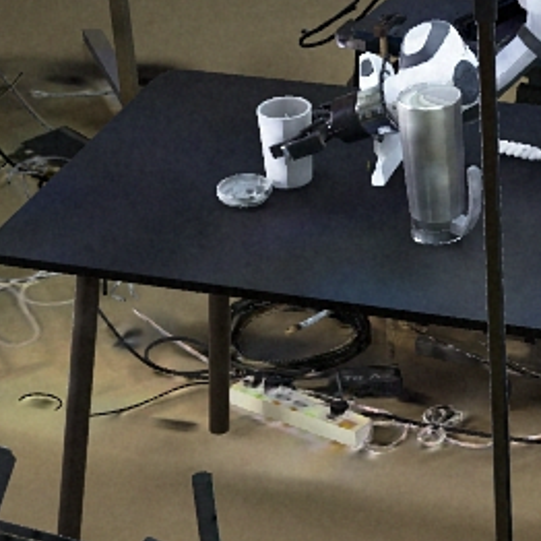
1. I need to know if the silver metal container at pixel (432, 219) is closer than 1.8 m to the camera. (Y/N)
N
2. Tell me the distance from the viewpoint to the white mug at pixel (296, 112).
Estimated at 4.09 m.
3. If you measured straight from point (378, 296) to the plastic lid at pixel (230, 193) with a ruler, what would you get?
approx 0.42 m
4. Please report the distance between the lens and the plastic lid at pixel (230, 193).
About 4.08 m from the camera.
5. Guess how far point (335, 217) is from the lens.
3.98 m from the camera.
6. Distance of point (457, 100) from the lens?
Roughly 3.78 m from the viewpoint.
7. Distance of point (378, 296) from the lens?
It's roughly 3.76 m from the lens.
